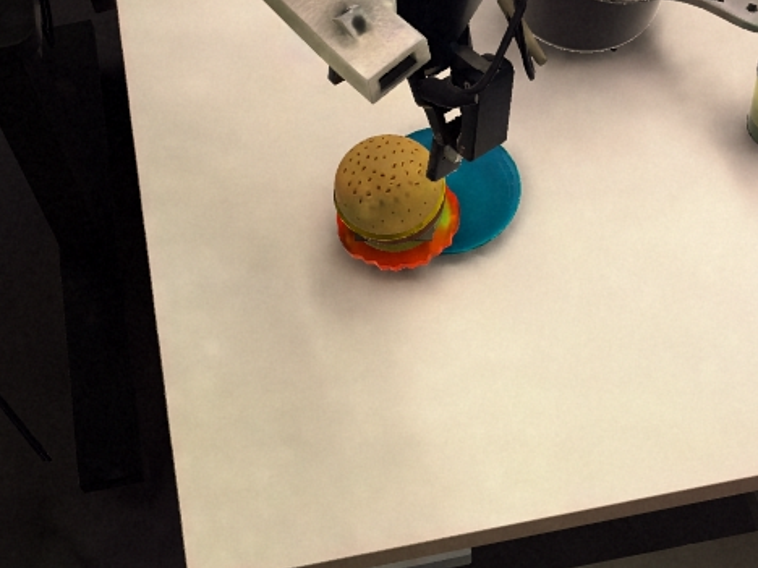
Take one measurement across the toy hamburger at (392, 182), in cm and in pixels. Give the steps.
True size ≈ 8.4 cm
Edge pixels: (386, 134), (405, 266)
Size in pixels = √((405 − 386)² + (266 − 134)²) = 133 px
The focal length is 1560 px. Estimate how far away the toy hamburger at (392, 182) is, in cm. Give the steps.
Distance = focal length × true size / size in pixels = 1560 × 8.4 / 133 = 98.5 cm
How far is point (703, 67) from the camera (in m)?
1.048
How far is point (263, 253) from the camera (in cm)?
101.6
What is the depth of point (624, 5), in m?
1.003
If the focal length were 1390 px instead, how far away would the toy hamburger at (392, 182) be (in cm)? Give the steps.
Distance = focal length × true size / size in pixels = 1390 × 8.4 / 133 = 87.8 cm
